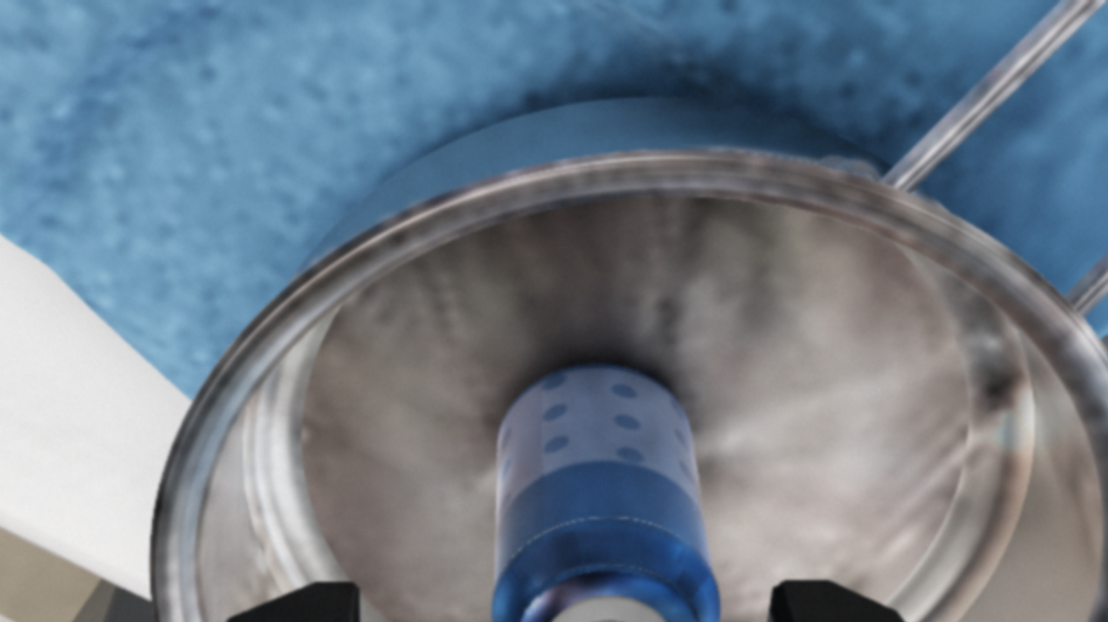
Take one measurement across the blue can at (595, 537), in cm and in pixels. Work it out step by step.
True size ~ 2.1 cm
Opposite edges: (496, 537), (707, 537)
Size in pixels = 707 - 496 = 211 px
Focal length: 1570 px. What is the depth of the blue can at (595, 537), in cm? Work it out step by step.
Depth = focal length * true size / size in pixels = 1570 * 2.1 / 211 = 15.6 cm
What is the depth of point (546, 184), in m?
0.128
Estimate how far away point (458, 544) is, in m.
0.185
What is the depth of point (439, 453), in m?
0.178
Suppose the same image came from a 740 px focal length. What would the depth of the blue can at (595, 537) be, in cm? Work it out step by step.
Depth = focal length * true size / size in pixels = 740 * 2.1 / 211 = 7.4 cm
